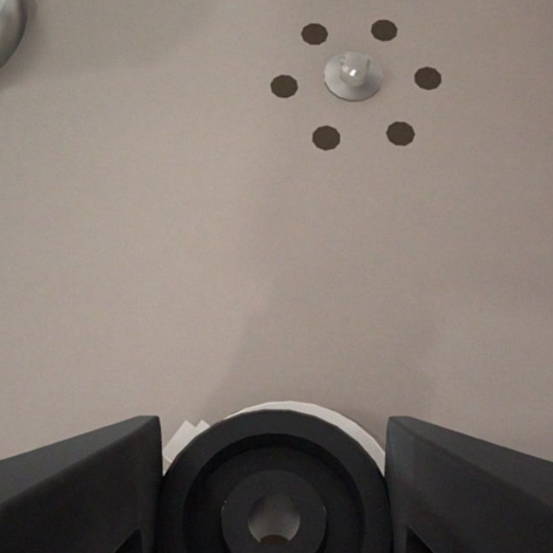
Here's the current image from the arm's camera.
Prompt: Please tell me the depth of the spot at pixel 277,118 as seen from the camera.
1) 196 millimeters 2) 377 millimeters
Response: 1) 196 millimeters

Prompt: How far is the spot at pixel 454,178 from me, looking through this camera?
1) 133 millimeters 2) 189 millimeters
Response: 2) 189 millimeters

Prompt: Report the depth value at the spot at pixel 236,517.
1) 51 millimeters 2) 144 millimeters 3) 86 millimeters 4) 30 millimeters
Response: 3) 86 millimeters

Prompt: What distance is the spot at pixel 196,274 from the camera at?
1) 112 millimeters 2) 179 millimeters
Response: 2) 179 millimeters

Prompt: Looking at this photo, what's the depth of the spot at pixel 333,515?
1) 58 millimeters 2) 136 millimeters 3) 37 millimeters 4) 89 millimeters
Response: 4) 89 millimeters

